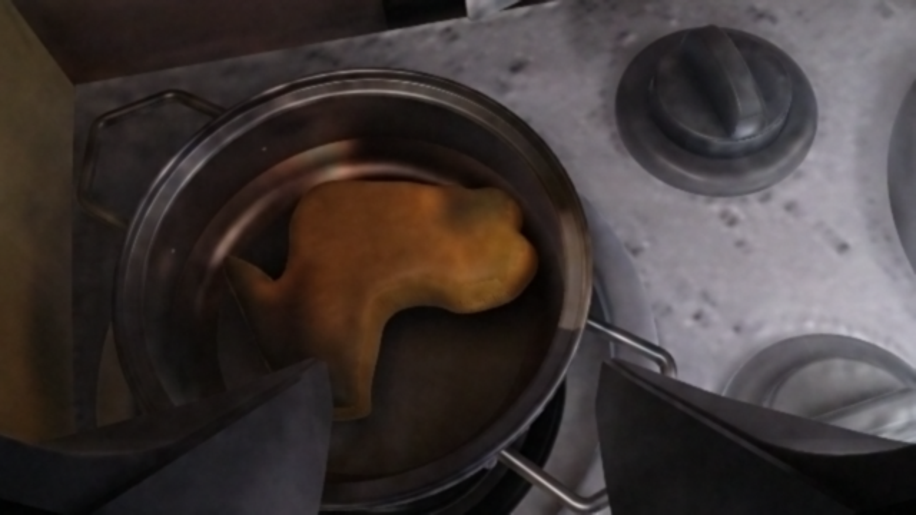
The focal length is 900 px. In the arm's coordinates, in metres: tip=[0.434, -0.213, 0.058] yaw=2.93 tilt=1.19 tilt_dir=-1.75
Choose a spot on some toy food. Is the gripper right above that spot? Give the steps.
Toy food: at (337, 295)
Where the gripper would land: (480, 463)
Error right in the picture ≈ -0.029 m
Error up in the picture ≈ 0.033 m
Picture right, in the arm's axes = (cos(yaw), sin(yaw)) = (cos(2.93), sin(2.93)) = (-0.978, 0.210)
Picture up, in the arm's axes = (-sin(yaw), cos(yaw)) = (-0.210, -0.978)
Move = error right · picture right + error up · picture up = -0.029 · (-0.978, 0.210) + 0.033 · (-0.210, -0.978) = (0.021, -0.038) m
Goal = tip + move = (0.434, -0.213) + (0.021, -0.038) = (0.455, -0.251) m
Length of the move = √(0.021² + (-0.038)²) = 0.043 m
Lined up (within 0.02 m)? 0.043 ≥ 0.02, so no
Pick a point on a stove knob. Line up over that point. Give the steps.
Stove knob: at (713, 80)
Where the gripper would land: (480, 463)
Error right in the picture ≈ 0.061 m
Error up in the picture ≈ 0.099 m
Picture right, in the arm's axes = (cos(yaw), sin(yaw)) = (cos(2.93), sin(2.93)) = (-0.978, 0.210)
Picture up, in the arm's axes = (-sin(yaw), cos(yaw)) = (-0.210, -0.978)
Move = error right · picture right + error up · picture up = 0.061 · (-0.978, 0.210) + 0.099 · (-0.210, -0.978) = (-0.080, -0.084) m
Goal = tip + move = (0.434, -0.213) + (-0.080, -0.084) = (0.354, -0.297) m
Length of the move = √((-0.080)² + (-0.084)²) = 0.116 m
Lined up before moving (within 0.02 m)? 0.116 ≥ 0.02, so no
